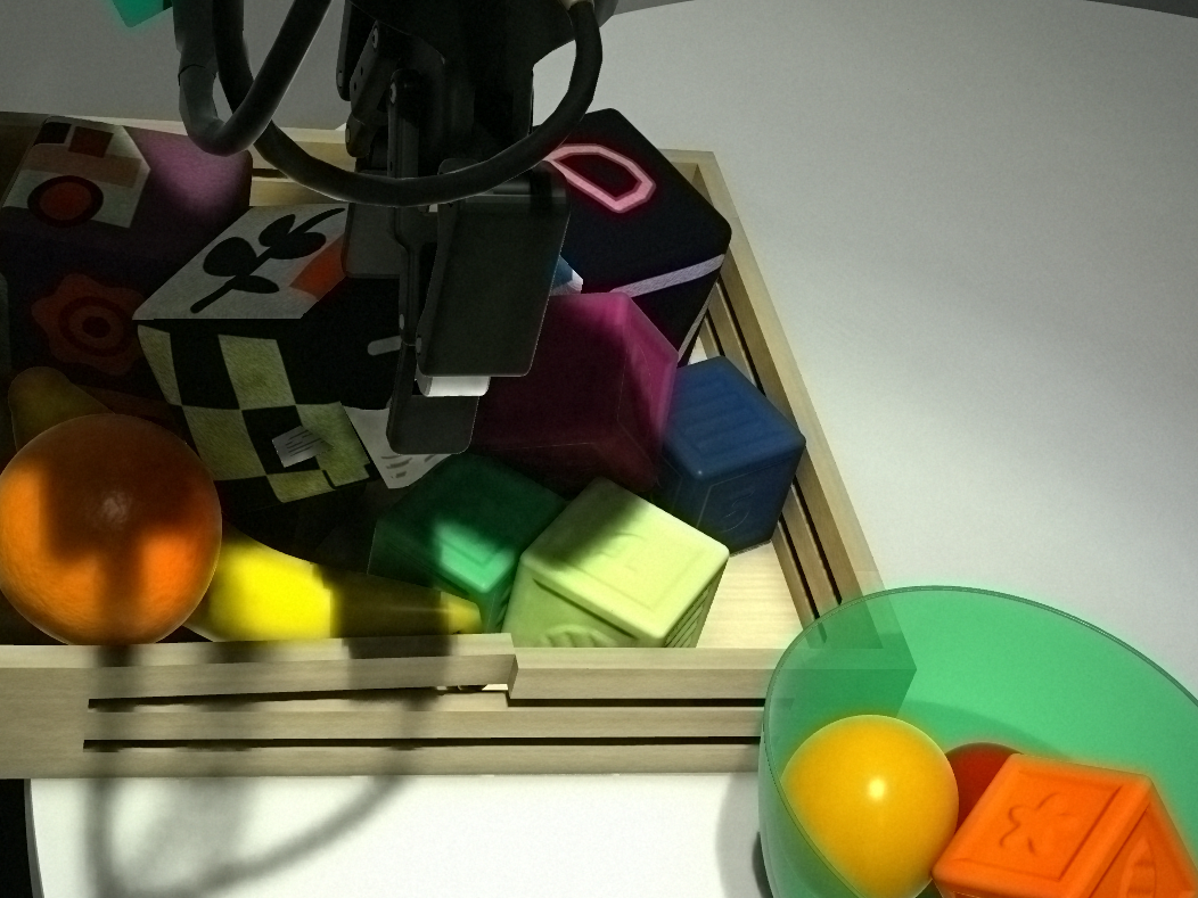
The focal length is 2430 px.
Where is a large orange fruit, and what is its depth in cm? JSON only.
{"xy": [104, 569], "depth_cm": 70.6}
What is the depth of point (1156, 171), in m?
1.14
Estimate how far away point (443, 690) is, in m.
0.76
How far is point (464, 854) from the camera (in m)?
0.75
